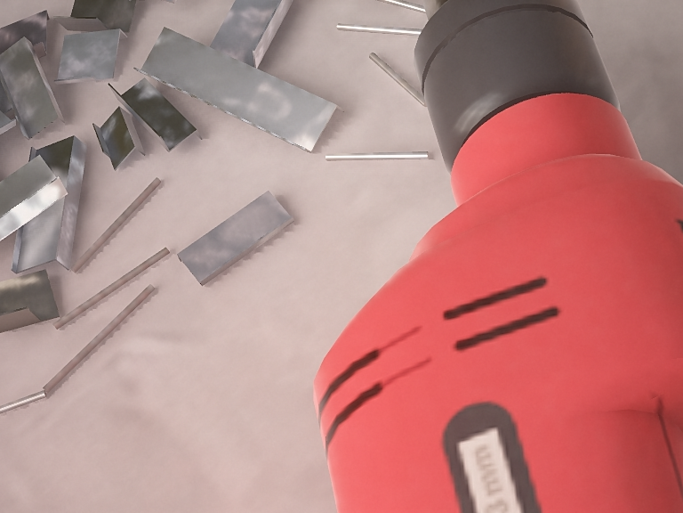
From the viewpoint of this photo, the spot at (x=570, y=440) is 331 millimeters away.
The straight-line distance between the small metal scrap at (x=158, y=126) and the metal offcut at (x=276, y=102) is 33 millimeters.
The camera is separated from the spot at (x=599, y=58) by 413 millimeters.
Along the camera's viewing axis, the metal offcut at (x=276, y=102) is 494 millimeters out.
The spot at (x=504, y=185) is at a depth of 375 millimeters.
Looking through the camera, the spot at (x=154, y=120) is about 505 millimeters away.
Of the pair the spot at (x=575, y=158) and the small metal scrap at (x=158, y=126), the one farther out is the small metal scrap at (x=158, y=126).
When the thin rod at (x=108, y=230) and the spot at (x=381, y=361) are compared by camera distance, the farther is the thin rod at (x=108, y=230).
